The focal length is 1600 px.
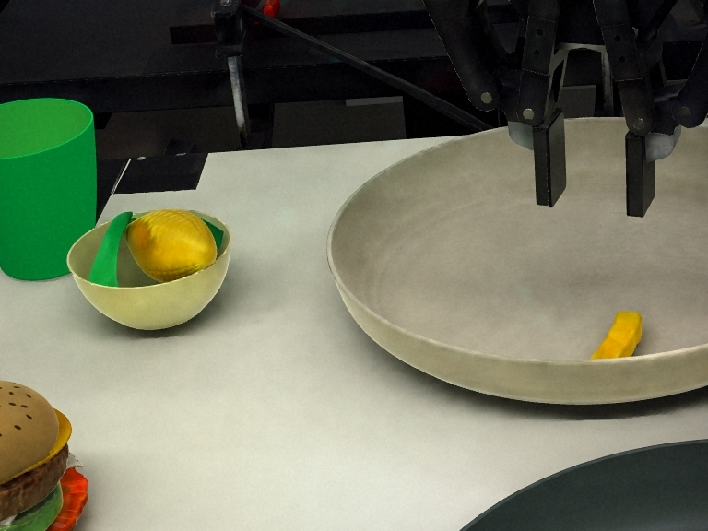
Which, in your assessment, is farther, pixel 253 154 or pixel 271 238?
pixel 253 154

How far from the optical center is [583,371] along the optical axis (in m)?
0.664

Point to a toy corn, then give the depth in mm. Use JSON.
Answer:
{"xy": [195, 240], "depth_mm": 763}

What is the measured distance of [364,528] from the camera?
2.100 ft

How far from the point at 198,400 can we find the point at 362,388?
7.6 cm

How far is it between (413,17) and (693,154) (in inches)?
9.48

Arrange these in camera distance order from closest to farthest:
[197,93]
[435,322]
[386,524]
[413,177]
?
[386,524]
[435,322]
[413,177]
[197,93]

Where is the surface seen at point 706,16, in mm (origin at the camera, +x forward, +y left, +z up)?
(609, -134, 95)

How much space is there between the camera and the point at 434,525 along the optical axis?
0.638 meters

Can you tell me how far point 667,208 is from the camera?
843 mm

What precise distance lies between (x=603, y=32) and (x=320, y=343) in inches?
8.81

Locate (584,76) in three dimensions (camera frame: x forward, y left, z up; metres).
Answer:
(0.979, -0.141, 0.116)

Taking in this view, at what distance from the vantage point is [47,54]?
3.452 ft

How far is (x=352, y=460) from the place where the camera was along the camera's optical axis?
2.237 ft

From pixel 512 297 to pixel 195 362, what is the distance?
6.12 inches

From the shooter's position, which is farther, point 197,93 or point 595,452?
point 197,93

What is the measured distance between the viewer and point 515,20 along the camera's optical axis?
101.7 centimetres

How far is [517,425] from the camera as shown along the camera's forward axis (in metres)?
0.692

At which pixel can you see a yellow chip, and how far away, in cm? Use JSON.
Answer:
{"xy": [627, 325], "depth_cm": 72.2}
